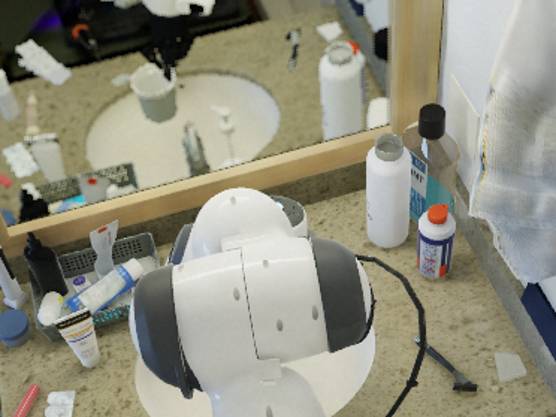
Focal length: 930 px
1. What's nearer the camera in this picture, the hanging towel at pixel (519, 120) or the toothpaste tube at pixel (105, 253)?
The hanging towel
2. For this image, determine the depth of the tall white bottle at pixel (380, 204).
165 centimetres
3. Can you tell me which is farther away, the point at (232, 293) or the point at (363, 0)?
The point at (363, 0)
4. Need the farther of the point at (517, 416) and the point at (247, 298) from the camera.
The point at (517, 416)
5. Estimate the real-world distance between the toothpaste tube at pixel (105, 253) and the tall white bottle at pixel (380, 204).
50 centimetres
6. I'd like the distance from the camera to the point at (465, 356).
159 centimetres
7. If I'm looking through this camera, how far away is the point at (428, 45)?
160 centimetres
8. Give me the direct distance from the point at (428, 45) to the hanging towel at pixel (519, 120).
42 centimetres
